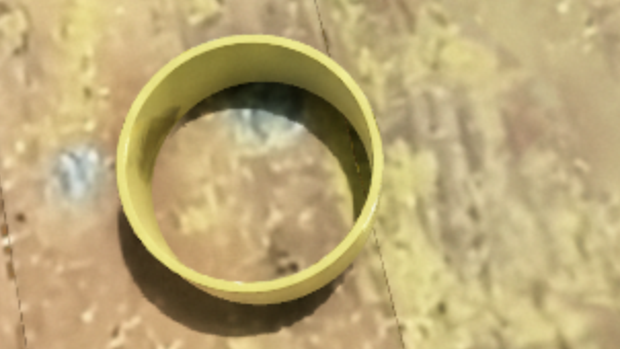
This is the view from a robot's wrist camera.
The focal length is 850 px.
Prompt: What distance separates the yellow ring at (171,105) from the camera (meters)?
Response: Approximately 0.181 meters.

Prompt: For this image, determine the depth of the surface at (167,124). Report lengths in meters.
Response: Approximately 0.185 meters.

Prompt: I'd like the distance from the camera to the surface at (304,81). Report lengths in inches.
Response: I'd say 7.3 inches.

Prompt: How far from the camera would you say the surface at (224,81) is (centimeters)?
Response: The depth is 18.7 centimeters.

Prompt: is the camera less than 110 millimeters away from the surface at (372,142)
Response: no

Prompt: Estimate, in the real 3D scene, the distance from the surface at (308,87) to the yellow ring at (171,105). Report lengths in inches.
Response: That's roughly 1.2 inches.

